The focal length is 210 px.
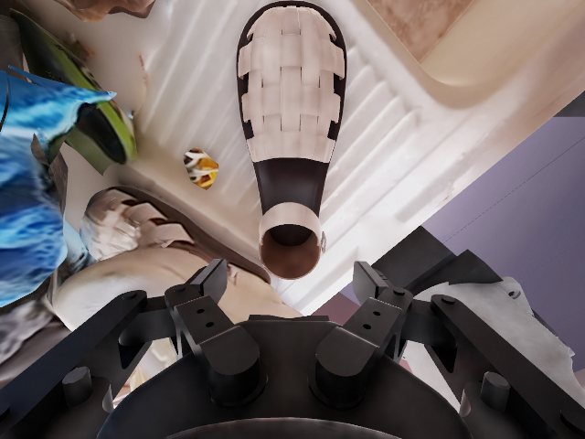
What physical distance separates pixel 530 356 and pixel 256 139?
0.315 m

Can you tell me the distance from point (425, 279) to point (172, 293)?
1.033ft

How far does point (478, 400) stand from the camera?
0.058m

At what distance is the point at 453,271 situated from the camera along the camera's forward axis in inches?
10.68

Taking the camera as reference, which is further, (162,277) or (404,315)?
(162,277)

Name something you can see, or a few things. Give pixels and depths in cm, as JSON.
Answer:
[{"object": "white woven sandal", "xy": [286, 128], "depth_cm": 16.7}]

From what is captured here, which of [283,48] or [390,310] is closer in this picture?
[390,310]

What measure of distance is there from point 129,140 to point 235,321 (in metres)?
0.207

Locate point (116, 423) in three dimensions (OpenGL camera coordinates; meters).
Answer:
(-0.038, -0.044, -0.046)

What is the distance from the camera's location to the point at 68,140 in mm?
195

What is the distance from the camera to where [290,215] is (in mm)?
182

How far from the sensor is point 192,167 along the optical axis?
220mm

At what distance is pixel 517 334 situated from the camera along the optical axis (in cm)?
21.3

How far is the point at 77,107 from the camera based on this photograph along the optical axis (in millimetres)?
120

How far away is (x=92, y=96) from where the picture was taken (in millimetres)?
123

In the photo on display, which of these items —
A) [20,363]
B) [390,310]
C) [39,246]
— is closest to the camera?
[390,310]

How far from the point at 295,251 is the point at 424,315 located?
0.173 m

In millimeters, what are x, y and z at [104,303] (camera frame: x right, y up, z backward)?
(-159, -71, -181)
